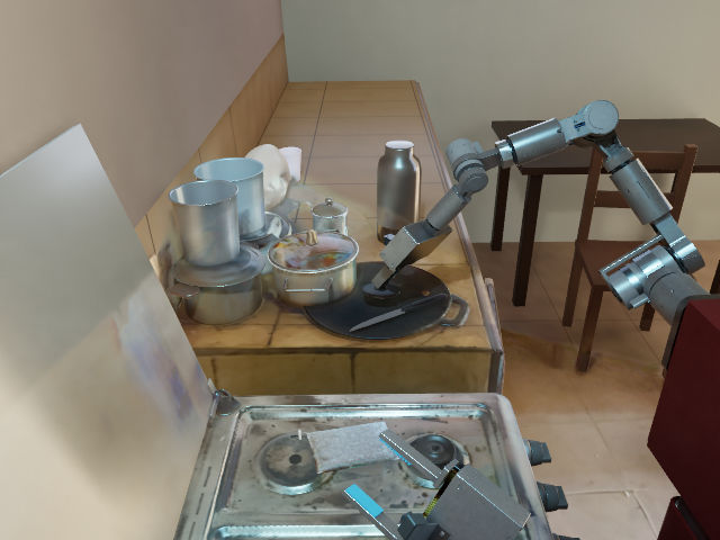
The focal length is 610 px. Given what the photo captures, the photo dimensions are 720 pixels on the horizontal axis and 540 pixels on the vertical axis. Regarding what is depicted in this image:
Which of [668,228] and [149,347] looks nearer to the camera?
[149,347]

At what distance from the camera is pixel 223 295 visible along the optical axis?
1.24 m

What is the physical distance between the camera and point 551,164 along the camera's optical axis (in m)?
2.74

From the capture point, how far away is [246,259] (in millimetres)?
1281

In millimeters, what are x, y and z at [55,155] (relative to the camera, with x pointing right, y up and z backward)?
(-391, 147, -789)

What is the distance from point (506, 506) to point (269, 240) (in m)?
0.91

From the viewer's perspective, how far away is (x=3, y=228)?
66.6 cm

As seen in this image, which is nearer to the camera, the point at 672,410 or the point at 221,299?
the point at 672,410

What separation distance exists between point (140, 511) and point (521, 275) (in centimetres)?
250.0

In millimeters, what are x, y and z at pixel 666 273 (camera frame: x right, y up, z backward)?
(538, -7, -1078)

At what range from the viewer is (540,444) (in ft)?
3.44

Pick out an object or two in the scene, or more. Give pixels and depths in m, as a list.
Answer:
- shiny steel pot (201, 235): 1.211 m
- glass lid (332, 244): 1.315 m

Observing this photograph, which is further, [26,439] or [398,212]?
[398,212]

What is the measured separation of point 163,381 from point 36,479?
0.31 metres

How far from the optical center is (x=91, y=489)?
2.317 ft

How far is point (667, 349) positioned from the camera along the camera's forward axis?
984 mm

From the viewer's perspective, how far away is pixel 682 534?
97.6 cm

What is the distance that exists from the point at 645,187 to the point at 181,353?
2.843 feet
